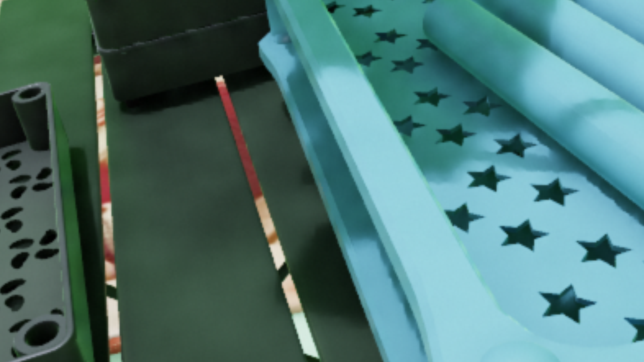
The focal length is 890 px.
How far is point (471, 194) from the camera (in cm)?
23.1
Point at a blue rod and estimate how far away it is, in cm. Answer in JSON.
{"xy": [531, 76], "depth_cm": 24.4}
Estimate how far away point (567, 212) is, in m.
0.219
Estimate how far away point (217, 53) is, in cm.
40.9
